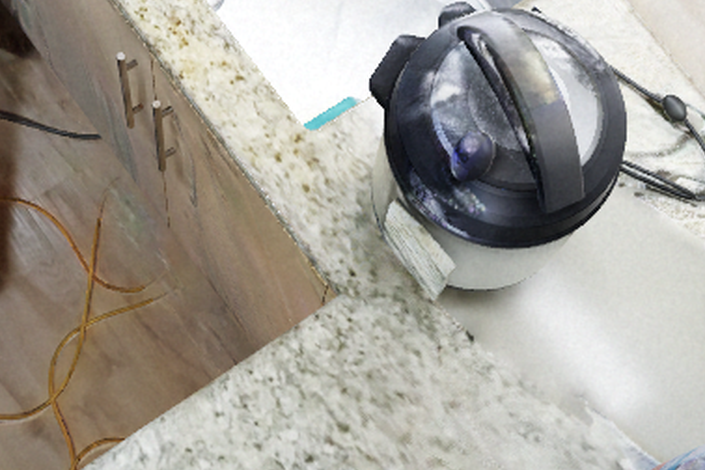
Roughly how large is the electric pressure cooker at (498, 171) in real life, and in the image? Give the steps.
True span ≈ 30.6 cm
Endpoints: (493, 7), (503, 288)
Span in the image = √((503 - 493)² + (288 - 7)²) = 281 px
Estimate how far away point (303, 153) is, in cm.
133.0
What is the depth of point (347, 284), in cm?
129.4
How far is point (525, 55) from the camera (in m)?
1.05
